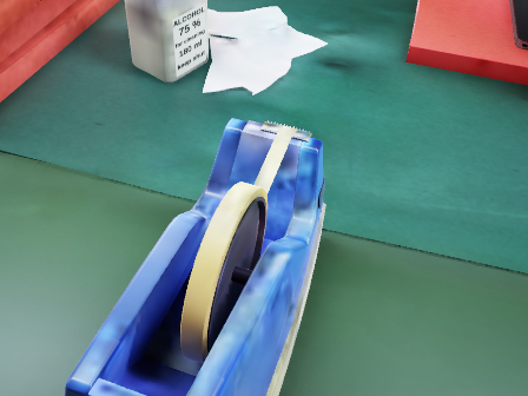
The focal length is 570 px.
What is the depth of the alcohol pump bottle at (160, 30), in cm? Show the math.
Real span ≈ 7.1 cm
Endpoints: (128, 32), (207, 28)
Apparent span = √((207 - 128)² + (32 - 28)²) = 79 px
Depth = focal length · real span / apparent span = 570 · 7.1 / 79 = 51.2 cm
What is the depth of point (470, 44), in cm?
56.1
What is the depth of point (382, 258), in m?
0.391
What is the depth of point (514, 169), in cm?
46.1
